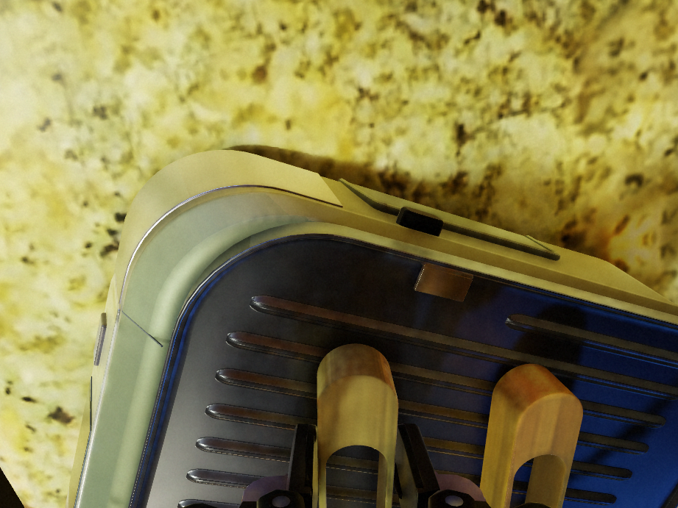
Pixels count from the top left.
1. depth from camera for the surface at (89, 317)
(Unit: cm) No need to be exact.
24 centimeters
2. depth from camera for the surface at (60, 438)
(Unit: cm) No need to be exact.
26 centimeters
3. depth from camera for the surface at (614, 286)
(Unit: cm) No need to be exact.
21 centimeters
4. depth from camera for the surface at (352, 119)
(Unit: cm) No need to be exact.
23 centimeters
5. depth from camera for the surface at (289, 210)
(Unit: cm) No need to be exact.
16 centimeters
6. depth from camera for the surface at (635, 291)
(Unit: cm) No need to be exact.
22 centimeters
